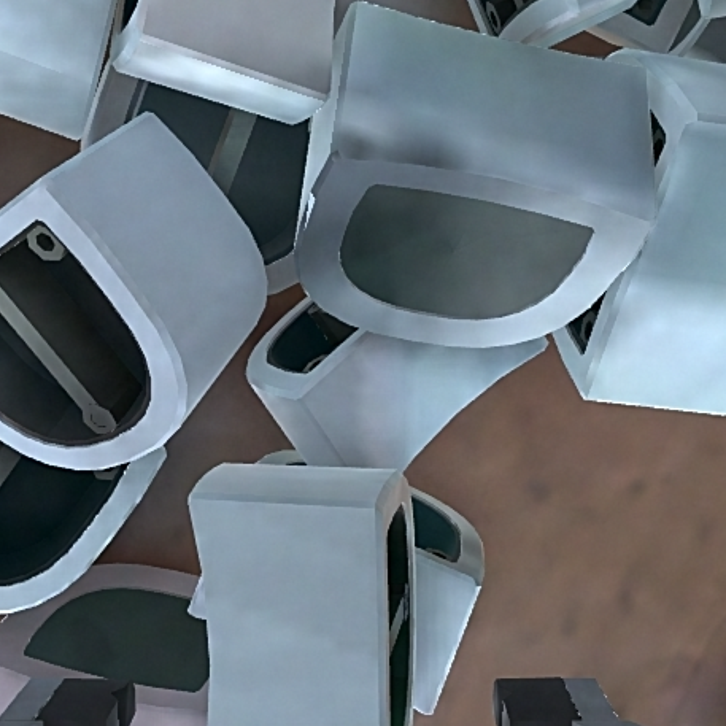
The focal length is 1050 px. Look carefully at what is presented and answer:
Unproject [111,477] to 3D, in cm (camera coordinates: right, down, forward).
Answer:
(-4.3, 1.9, 18.1)

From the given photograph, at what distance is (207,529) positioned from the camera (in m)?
0.142

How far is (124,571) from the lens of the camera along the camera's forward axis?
0.213 m

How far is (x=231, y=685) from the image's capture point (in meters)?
0.144

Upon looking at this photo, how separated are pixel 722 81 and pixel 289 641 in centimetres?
9.8

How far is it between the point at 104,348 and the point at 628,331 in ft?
0.256

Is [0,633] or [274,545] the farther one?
[0,633]

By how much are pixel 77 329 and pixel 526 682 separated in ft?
0.271

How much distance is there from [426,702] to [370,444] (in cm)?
4.7

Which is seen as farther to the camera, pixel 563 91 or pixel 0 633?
pixel 0 633

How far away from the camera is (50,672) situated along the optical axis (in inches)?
7.22

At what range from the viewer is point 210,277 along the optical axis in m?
0.149

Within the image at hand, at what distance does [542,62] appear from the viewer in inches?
5.72

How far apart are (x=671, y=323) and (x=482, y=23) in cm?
5.8

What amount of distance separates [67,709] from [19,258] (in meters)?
0.062

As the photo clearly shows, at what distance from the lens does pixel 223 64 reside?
12.9 cm

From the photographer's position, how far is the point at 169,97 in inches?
6.89

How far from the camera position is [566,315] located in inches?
6.32

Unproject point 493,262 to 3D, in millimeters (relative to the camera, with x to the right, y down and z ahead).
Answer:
(19, -15, 154)

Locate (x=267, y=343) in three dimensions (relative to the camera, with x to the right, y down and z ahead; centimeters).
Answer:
(-1.8, -0.4, 19.6)
